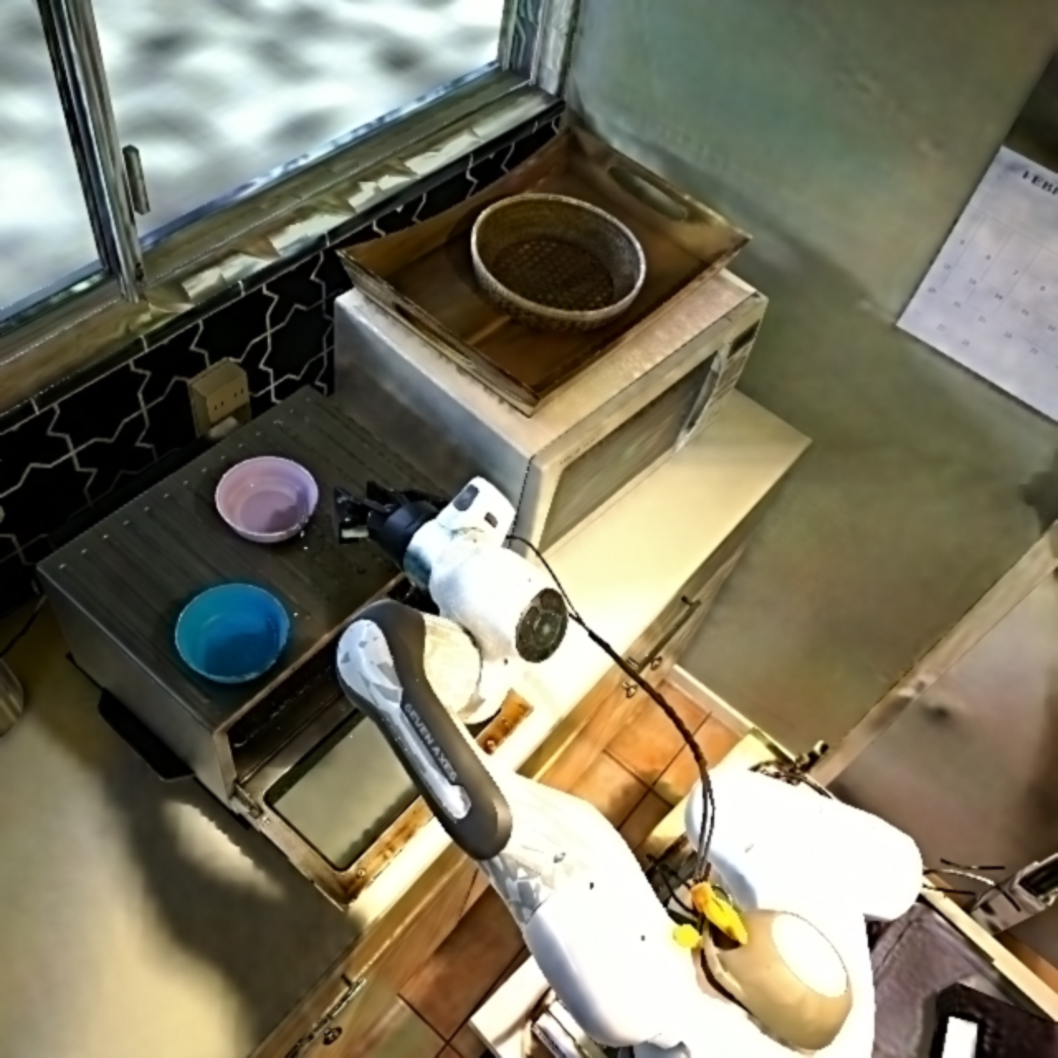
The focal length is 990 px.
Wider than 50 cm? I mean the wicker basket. No
